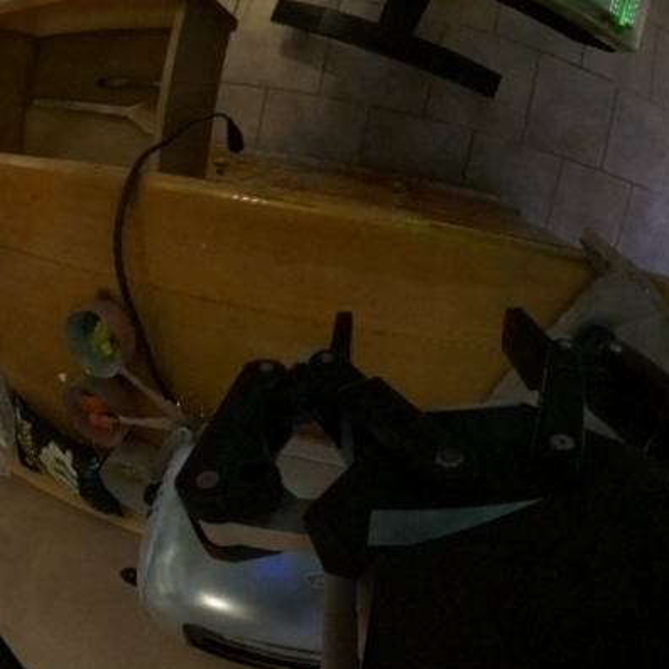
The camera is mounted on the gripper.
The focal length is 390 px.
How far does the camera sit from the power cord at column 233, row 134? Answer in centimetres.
41.3 cm
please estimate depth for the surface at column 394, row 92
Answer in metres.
0.918 m
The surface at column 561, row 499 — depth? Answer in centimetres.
3.9 cm
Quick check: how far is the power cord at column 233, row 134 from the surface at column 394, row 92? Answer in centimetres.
72.4 cm
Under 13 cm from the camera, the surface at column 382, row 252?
nope
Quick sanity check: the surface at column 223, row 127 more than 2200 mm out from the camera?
nope
